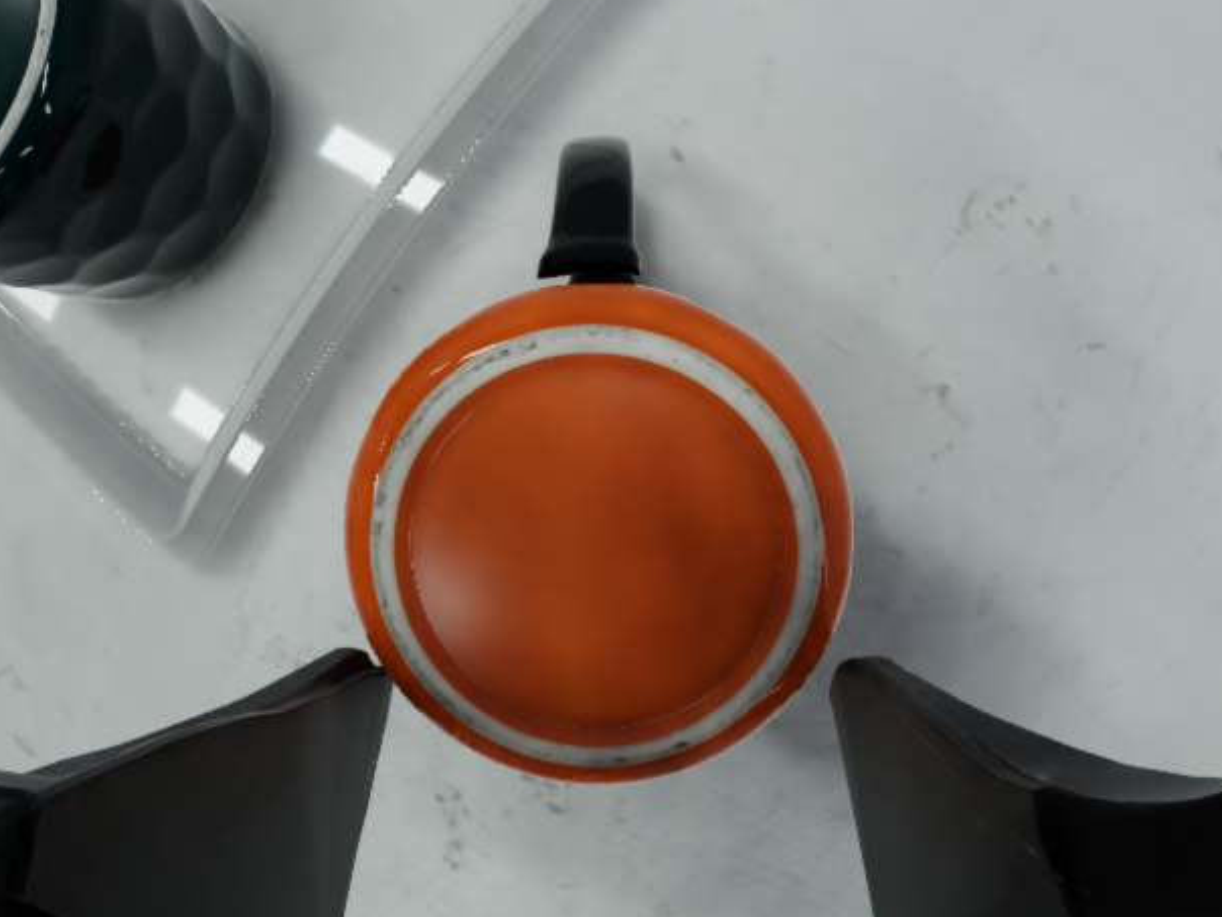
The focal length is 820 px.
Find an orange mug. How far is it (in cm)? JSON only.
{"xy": [618, 519], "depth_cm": 12.4}
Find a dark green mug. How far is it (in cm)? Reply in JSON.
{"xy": [41, 124], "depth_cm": 11.0}
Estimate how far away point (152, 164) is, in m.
0.145
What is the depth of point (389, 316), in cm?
20.2
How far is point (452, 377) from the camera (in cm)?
11.8
